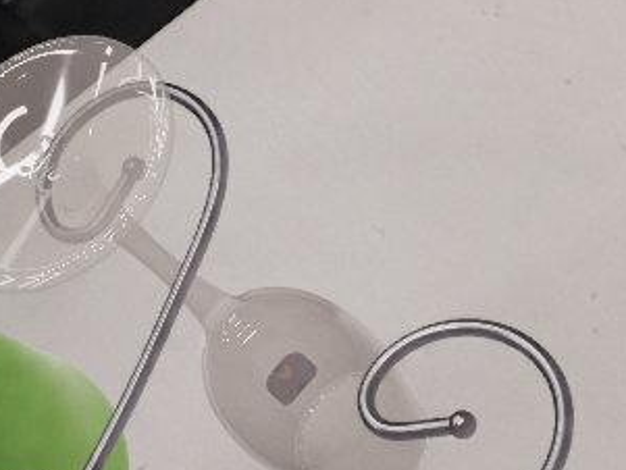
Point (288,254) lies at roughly 74 centimetres from the camera.
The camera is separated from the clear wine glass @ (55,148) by 38 centimetres.
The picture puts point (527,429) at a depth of 69 centimetres.
